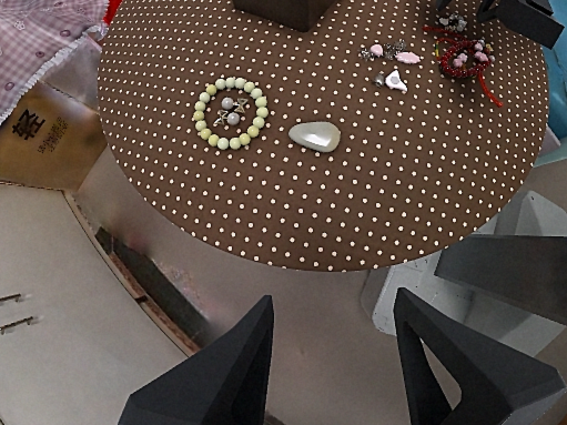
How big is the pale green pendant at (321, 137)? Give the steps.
Actual size ≈ 4.2 cm
Edges: (289, 137), (340, 137)
Size in the image = 340 - 289 = 51 px
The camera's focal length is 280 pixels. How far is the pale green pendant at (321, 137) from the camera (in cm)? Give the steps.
Distance from the camera = focal length × actual size / size in the image = 280 × 4.2 / 51 = 23.1 cm
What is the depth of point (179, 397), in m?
0.045
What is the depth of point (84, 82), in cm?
67.1
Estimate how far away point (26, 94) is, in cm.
46.3
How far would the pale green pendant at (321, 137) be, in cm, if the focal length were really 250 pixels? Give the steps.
Distance from the camera = focal length × actual size / size in the image = 250 × 4.2 / 51 = 20.6 cm
